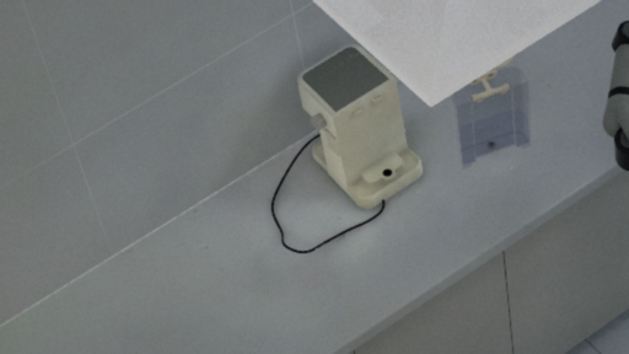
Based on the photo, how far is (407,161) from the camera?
14.839ft

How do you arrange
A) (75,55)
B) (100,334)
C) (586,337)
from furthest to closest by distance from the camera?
1. (586,337)
2. (100,334)
3. (75,55)

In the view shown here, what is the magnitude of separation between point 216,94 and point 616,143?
1035mm

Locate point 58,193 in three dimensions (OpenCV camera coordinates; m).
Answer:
(-0.585, 0.038, 4.265)

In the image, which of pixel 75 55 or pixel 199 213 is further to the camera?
pixel 199 213

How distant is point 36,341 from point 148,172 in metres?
0.472

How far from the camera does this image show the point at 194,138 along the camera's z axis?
4.429 meters

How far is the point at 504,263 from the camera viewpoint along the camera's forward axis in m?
4.568

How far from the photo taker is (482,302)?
4.607 metres

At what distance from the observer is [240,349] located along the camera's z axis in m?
4.275

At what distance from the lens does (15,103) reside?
4.020m

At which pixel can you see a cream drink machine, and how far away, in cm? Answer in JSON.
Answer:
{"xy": [365, 161], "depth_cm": 448.7}

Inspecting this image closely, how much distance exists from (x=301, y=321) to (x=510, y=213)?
566 mm

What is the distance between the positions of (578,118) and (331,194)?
2.090ft

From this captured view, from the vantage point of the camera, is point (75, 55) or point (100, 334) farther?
point (100, 334)

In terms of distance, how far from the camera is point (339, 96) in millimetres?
4357

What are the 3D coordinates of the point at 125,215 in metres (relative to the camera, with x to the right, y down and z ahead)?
(-0.449, 0.092, 4.448)

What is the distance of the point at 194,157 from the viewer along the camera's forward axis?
4.471 metres
